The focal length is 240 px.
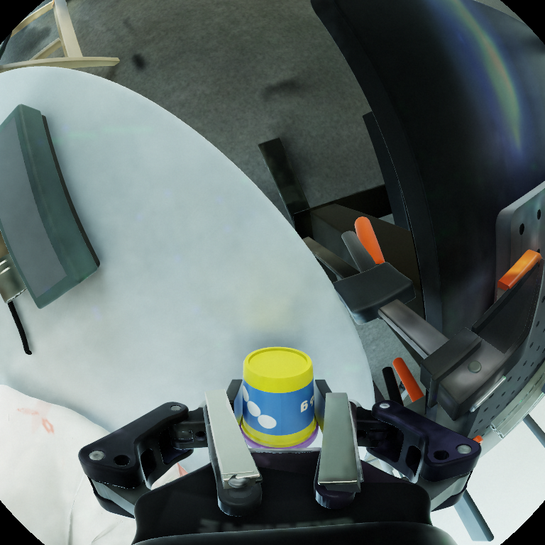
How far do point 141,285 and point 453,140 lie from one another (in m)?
0.18

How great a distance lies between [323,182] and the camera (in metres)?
0.84

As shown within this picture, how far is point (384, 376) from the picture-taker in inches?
12.27

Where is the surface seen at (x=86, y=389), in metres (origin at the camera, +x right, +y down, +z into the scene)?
(-0.172, 0.108, 0.162)

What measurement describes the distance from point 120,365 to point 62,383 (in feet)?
0.30

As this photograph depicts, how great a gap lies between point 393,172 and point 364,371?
2.182 ft

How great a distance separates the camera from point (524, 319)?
0.06 meters

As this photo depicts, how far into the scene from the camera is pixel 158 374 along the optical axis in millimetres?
162

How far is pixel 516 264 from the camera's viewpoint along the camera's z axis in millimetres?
79

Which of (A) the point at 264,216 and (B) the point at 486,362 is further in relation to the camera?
(A) the point at 264,216

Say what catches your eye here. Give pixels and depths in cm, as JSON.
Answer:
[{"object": "blue yellow container", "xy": [265, 399], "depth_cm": 11.1}, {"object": "grey rectangular block", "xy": [65, 262], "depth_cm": 9.8}]

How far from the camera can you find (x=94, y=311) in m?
0.14

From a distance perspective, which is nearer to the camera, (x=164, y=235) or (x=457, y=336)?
(x=457, y=336)

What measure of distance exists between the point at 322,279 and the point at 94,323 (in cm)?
16.5

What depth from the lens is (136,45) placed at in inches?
21.71

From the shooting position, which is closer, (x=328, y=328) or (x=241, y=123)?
(x=328, y=328)

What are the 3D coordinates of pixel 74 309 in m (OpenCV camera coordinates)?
(-0.145, 0.027, 0.138)

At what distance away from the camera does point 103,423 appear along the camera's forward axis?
0.588 feet
